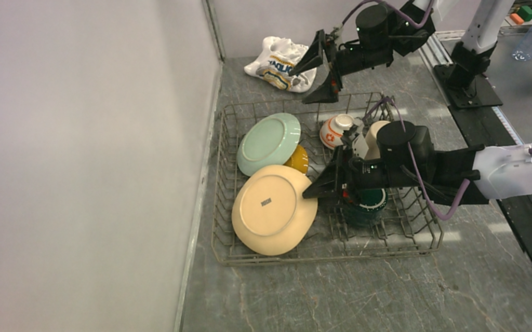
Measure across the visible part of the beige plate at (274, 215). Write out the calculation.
True size ≈ 19.5 cm
Opposite edges: (249, 247), (299, 171)
Size in pixels = √((299 - 249)² + (247 - 171)²) = 91 px
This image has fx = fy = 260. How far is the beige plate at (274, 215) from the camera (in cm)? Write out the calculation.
Depth = focal length × true size / size in pixels = 260 × 19.5 / 91 = 55.7 cm
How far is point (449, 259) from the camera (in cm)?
54.7
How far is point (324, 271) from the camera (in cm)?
55.4
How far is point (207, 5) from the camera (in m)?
0.875
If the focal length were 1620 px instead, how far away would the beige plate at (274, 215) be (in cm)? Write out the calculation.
Depth = focal length × true size / size in pixels = 1620 × 19.5 / 91 = 347.1 cm
